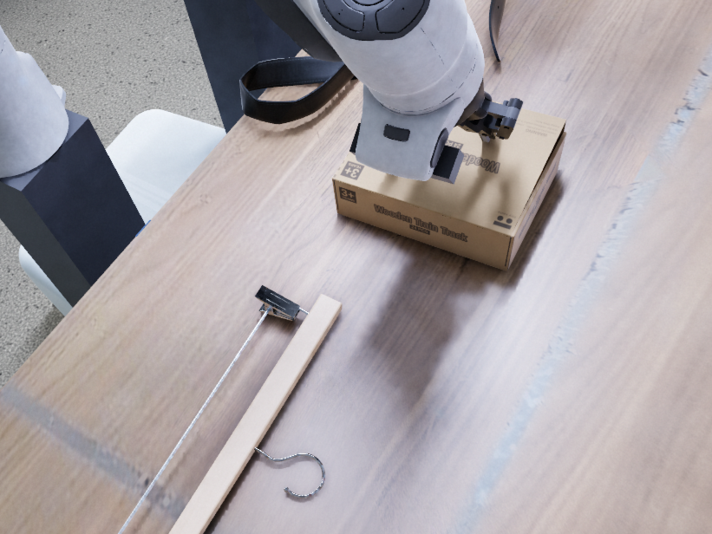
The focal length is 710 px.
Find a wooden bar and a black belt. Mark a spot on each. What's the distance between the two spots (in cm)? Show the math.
Wooden bar: pixel (276, 383), depth ≈ 69.3 cm
Black belt: pixel (311, 74), depth ≈ 90.7 cm
Gap across the image ≈ 38.6 cm
Depth gap = 90.7 - 69.3 = 21.4 cm
Straight-line distance = √(gap across the image² + depth gap²) = √(38.6² + 21.4²) = 44.1 cm
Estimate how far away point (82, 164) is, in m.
0.984
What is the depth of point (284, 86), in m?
0.918
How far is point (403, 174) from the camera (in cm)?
56.8
